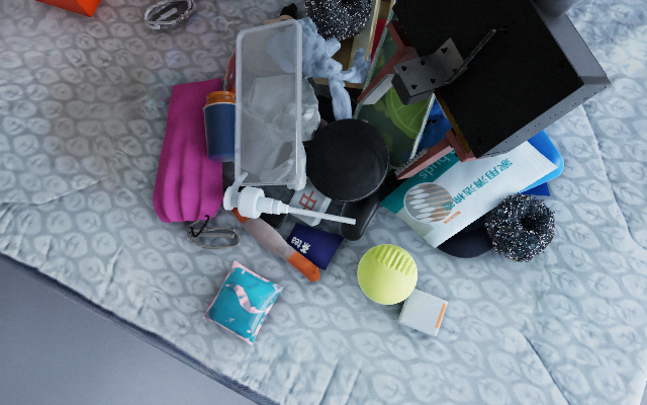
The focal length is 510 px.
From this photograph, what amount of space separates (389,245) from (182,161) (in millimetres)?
221

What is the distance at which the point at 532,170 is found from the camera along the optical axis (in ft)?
1.490

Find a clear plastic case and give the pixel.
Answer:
[269,46]

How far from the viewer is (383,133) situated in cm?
48.1

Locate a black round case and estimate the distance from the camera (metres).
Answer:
(345,172), 0.447 metres

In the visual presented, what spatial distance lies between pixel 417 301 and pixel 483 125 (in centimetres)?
17.6

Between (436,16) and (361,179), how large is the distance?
5.74 inches

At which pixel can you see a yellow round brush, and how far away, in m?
[379,268], 0.439 m

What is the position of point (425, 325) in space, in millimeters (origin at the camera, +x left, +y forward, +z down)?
(-90, 450, 109)

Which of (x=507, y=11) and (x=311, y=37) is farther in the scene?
(x=311, y=37)

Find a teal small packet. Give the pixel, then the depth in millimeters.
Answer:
(245, 287), 466 millimeters

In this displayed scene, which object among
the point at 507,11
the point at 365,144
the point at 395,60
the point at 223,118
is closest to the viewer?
the point at 507,11

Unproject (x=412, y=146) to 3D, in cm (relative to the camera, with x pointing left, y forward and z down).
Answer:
(-8.2, 46.8, -5.2)

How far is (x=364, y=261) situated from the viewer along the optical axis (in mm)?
449

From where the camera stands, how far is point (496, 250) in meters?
0.466

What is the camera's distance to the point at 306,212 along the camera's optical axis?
472 mm

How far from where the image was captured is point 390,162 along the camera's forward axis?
475 millimetres

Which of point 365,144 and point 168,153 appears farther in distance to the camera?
point 168,153

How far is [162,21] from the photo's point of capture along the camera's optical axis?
56.3cm

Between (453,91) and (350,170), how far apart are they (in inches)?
4.60

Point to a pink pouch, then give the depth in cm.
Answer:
(188, 175), 50.3 cm

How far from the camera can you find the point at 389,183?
487 millimetres

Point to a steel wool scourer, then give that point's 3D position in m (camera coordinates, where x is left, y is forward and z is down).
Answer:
[521, 218], at (-0.176, 0.453, 0.014)
